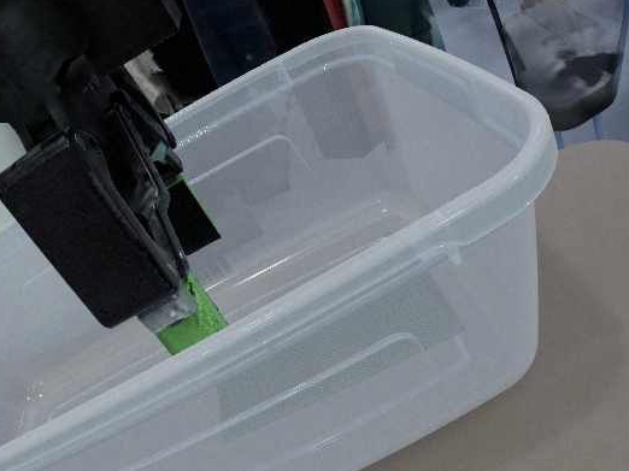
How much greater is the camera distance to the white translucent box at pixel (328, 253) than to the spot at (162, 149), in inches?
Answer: 3.6 inches
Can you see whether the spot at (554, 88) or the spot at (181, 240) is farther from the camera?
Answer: the spot at (554, 88)
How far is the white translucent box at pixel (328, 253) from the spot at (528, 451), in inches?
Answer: 7.0 inches
